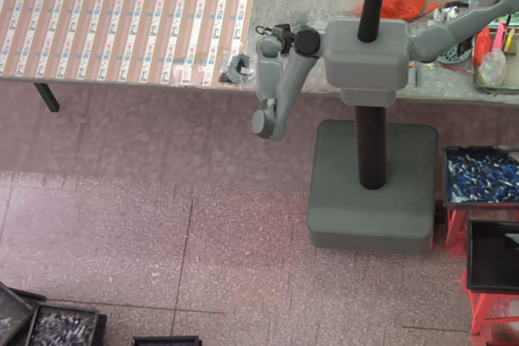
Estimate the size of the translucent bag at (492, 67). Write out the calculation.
True size ~ 14.1 cm
Opposite edges: (492, 52), (492, 85)
Apparent size = 85 - 52 = 33 px
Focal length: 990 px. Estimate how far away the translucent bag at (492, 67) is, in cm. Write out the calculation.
Distance from the camera = focal length * true size / apparent size = 990 * 14.1 / 33 = 423.0 cm
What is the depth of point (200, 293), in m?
4.647
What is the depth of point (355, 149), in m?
4.582
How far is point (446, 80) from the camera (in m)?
4.143
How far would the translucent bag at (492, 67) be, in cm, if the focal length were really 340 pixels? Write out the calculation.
Distance from the camera = focal length * true size / apparent size = 340 * 14.1 / 33 = 145.3 cm
